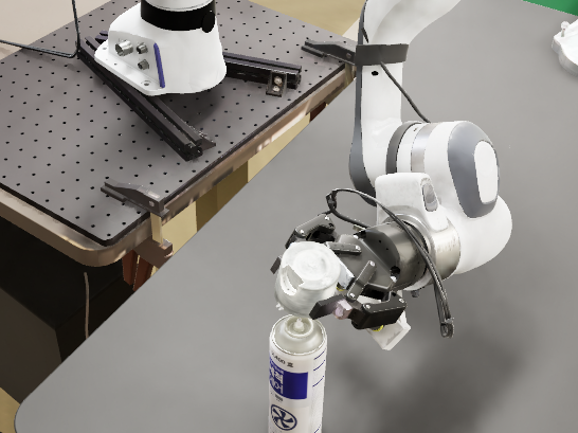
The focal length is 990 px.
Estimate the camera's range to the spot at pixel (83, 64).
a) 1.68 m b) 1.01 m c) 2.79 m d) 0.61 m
a)
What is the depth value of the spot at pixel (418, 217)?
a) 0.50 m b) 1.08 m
b)
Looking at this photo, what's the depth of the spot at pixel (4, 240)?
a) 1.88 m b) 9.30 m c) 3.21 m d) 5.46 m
a)
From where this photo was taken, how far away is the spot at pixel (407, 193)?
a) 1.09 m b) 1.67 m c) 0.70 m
a)
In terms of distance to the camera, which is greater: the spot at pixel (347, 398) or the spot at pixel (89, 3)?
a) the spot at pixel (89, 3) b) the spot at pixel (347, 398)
a)
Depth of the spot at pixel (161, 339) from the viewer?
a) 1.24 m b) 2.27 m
a)
